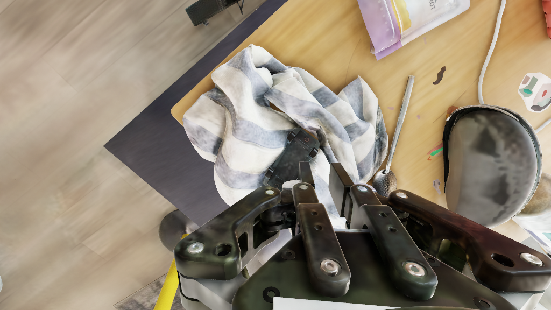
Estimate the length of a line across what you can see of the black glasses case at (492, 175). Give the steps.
Real span: about 14.0 cm
Opposite edges: (490, 104), (494, 227)
Apparent span = sqrt((494 - 490)^2 + (227 - 104)^2) = 123 px
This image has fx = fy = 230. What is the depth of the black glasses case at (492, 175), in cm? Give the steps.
Distance from the camera = focal length * real span / apparent span = 230 * 14.0 / 123 = 26.2 cm
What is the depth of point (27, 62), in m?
0.982
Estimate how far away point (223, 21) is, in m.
1.023
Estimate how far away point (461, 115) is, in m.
0.269
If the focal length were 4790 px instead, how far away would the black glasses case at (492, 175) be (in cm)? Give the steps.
Distance from the camera = focal length * real span / apparent span = 4790 * 14.0 / 123 = 545.2 cm
